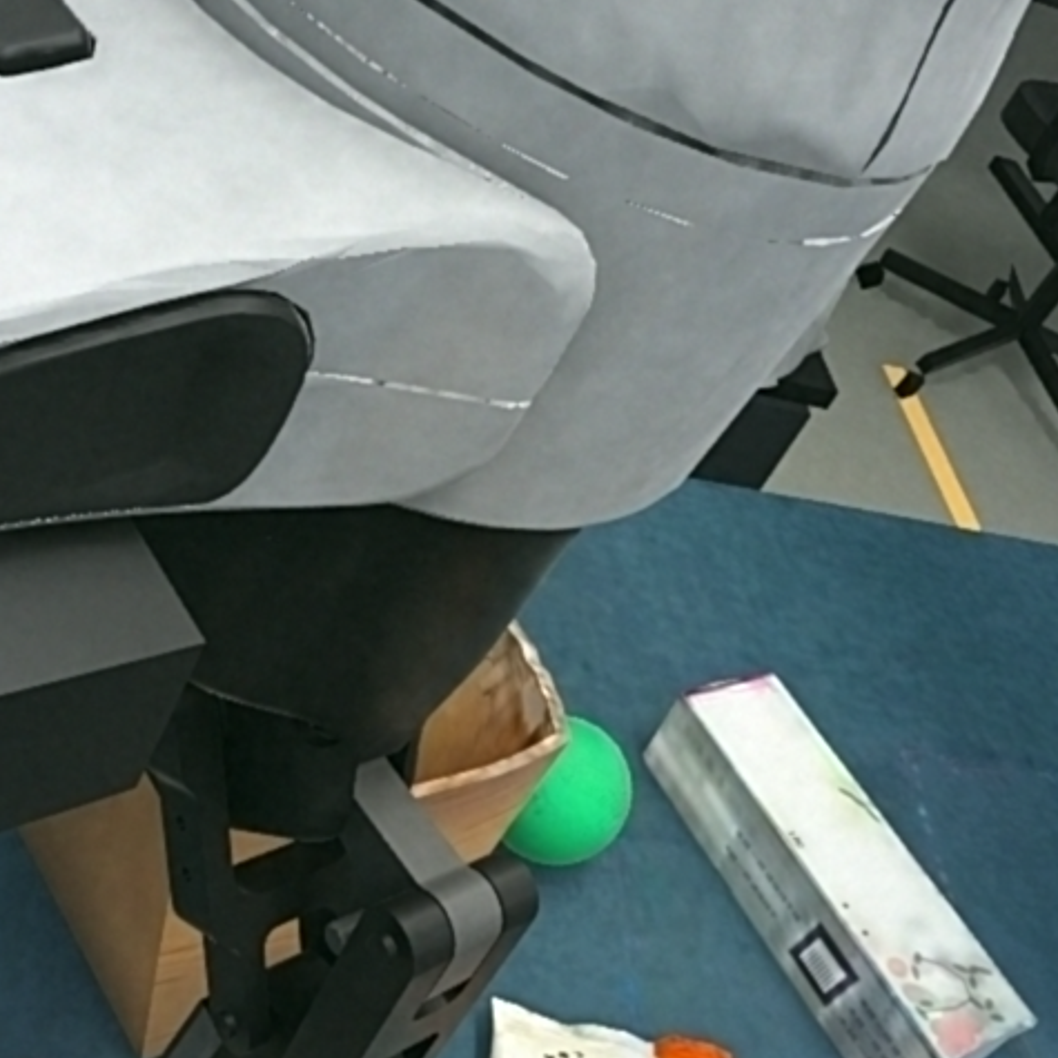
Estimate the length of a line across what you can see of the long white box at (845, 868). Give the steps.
True span ≈ 7.5 cm
Edges: (755, 928), (895, 835)
Span in pixels = √((895 − 755)² + (928 − 835)²) = 168 px
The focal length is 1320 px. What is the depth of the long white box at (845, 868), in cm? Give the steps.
Depth = focal length × true span ÷ span in pixels = 1320 × 7.5 ÷ 168 = 58.9 cm
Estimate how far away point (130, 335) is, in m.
0.097
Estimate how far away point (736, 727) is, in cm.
59.9
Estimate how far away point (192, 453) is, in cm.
11.3
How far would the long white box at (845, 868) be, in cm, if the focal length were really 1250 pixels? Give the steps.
Depth = focal length × true span ÷ span in pixels = 1250 × 7.5 ÷ 168 = 55.8 cm
